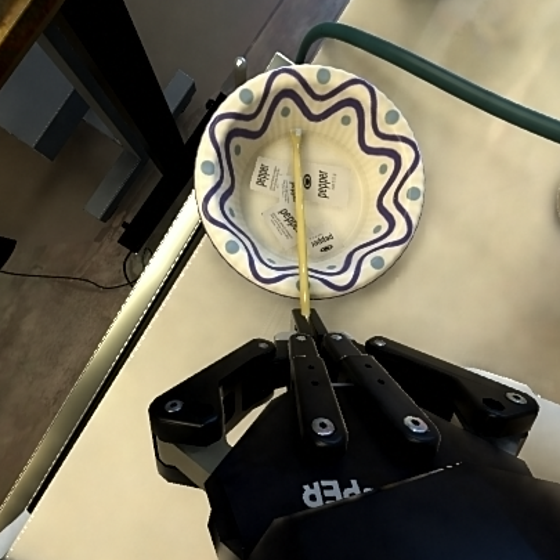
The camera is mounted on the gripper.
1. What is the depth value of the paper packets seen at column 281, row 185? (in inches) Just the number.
8.2
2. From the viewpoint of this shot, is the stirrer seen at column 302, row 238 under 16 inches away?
Yes.
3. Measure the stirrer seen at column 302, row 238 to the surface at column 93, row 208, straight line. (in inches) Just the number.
40.8
